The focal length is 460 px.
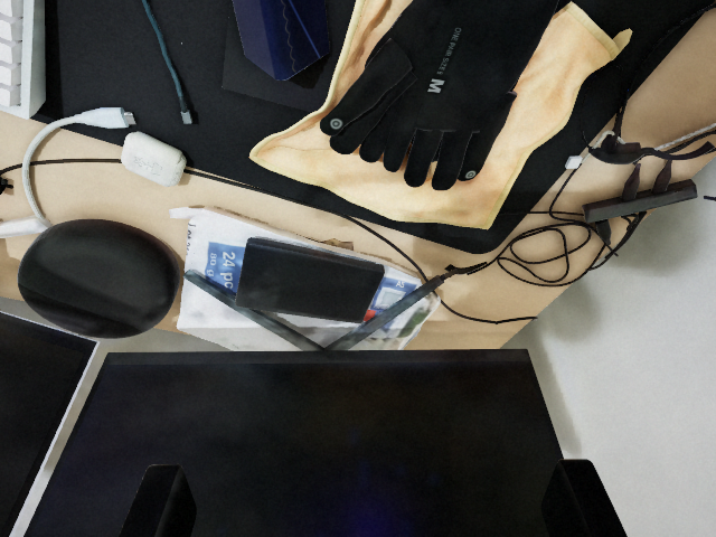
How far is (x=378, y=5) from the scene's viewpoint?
0.340 m

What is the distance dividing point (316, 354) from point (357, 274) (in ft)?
0.361

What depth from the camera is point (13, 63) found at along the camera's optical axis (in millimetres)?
377

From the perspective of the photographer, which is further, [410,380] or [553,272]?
[553,272]

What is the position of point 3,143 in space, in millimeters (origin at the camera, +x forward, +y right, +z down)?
(475, -369, -130)

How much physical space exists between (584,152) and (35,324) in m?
0.633

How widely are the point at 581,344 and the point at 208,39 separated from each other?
2.380 feet

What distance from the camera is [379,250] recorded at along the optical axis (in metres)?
0.588

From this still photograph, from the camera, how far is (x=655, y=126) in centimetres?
45.9

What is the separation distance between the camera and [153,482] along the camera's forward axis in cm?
9.9

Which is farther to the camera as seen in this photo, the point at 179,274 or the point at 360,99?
the point at 179,274

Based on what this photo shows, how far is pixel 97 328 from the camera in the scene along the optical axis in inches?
24.20

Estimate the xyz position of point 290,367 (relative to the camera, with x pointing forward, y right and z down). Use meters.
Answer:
(0.543, -0.081, 0.118)

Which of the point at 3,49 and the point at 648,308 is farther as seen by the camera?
the point at 648,308

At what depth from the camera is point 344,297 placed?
0.580m

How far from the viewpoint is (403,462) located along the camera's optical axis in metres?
0.463

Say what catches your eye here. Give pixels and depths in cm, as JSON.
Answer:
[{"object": "white cable", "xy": [122, 120], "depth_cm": 44.2}, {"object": "black rectangular slab", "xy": [338, 289], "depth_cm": 56.7}, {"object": "black hub", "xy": [662, 186], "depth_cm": 50.0}, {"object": "black oval case", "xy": [90, 286], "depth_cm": 55.8}, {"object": "black gloves", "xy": [451, 76], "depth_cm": 38.0}, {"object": "white case", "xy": [139, 160], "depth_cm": 45.9}]

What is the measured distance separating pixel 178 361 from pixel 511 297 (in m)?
0.457
